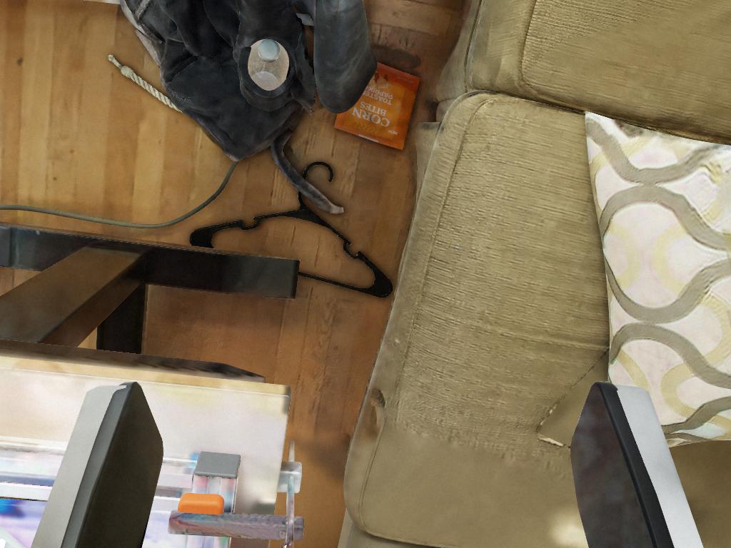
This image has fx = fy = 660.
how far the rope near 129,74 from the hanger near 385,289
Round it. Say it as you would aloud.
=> sixty-three centimetres
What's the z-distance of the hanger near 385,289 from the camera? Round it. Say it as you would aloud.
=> one hundred thirty-three centimetres
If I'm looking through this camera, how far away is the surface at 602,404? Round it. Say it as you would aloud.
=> ten centimetres
